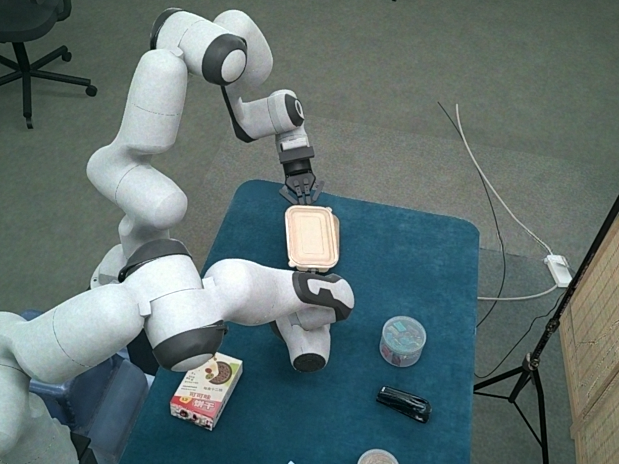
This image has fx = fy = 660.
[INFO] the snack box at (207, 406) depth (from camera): 1.4 m.
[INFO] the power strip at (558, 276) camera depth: 2.7 m.
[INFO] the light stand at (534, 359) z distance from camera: 1.9 m.
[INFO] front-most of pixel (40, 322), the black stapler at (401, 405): Pixel (40, 322).
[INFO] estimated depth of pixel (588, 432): 2.1 m.
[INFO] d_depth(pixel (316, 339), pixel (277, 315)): 0.2 m.
